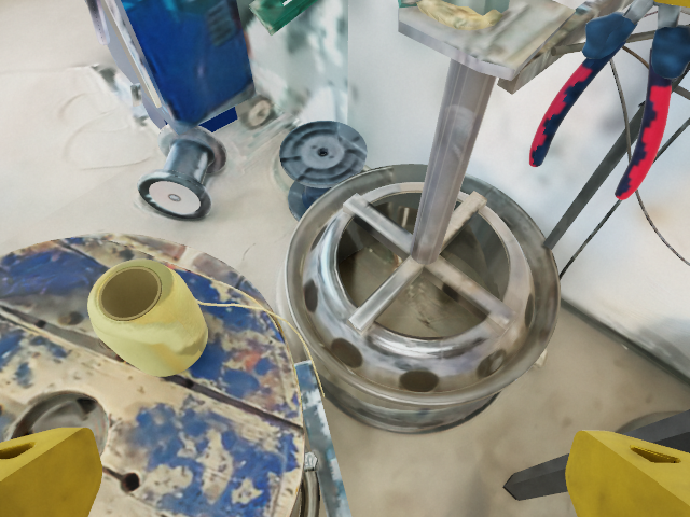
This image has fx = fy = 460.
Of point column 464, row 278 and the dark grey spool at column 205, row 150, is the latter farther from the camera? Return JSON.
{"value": true}

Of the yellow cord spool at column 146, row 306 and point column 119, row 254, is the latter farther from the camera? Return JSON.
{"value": true}

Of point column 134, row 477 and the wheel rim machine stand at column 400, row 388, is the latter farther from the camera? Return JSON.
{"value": true}

